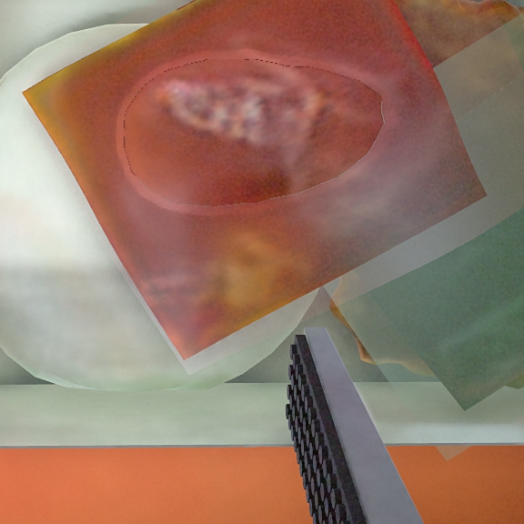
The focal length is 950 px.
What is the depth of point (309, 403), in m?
0.175
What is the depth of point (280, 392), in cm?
23.7
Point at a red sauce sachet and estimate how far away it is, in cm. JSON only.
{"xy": [321, 177], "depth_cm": 19.3}
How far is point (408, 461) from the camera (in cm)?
25.2
